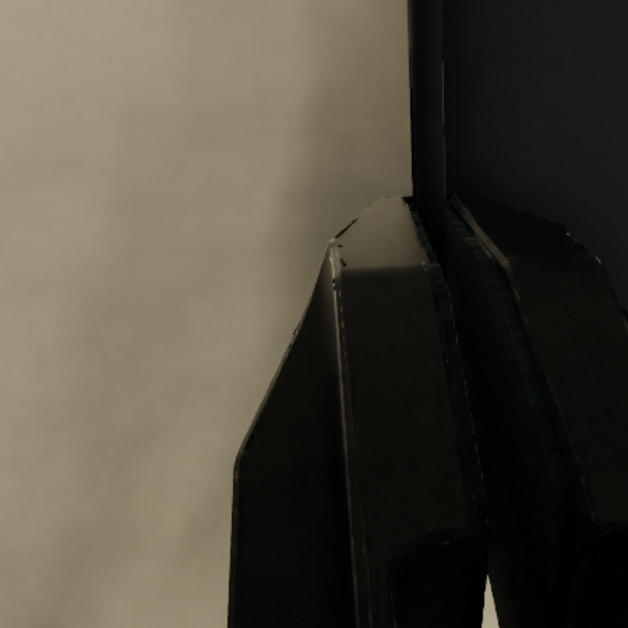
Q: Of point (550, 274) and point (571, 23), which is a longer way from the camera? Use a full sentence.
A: Of point (550, 274) and point (571, 23), the more remote from the camera is point (571, 23).
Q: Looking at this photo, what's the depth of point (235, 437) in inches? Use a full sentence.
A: The camera depth at point (235, 437) is 7.3 inches.
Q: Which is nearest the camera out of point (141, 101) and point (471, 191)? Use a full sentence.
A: Between point (141, 101) and point (471, 191), the one closer to the camera is point (471, 191).
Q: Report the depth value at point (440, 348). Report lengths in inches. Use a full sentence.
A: The camera is separated from point (440, 348) by 2.8 inches.
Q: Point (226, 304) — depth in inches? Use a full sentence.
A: The estimated depth of point (226, 304) from the camera is 7.0 inches.
